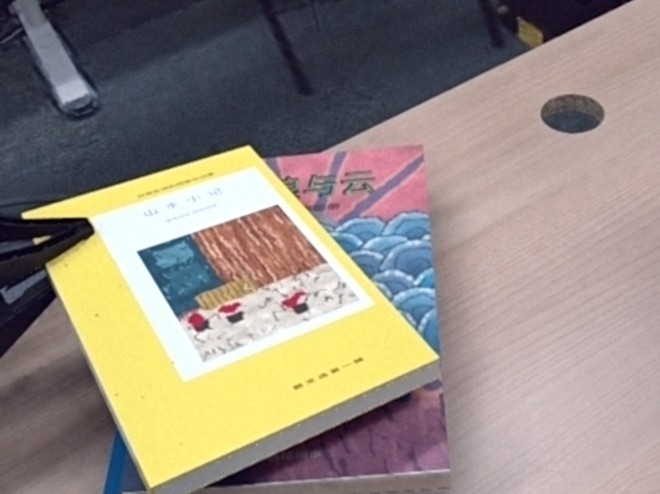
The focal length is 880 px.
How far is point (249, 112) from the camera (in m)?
1.827
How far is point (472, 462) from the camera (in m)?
0.480
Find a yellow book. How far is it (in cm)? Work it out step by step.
Location: (240, 312)
Endpoints: (87, 362), (339, 245)
Size in pixels = √((339 - 87)² + (362 - 245)²) = 278 px
Real size ≈ 14.5 cm
Distance from the camera = focal length × real size / size in pixels = 880 × 14.5 / 278 = 45.9 cm
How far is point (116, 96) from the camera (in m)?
1.910
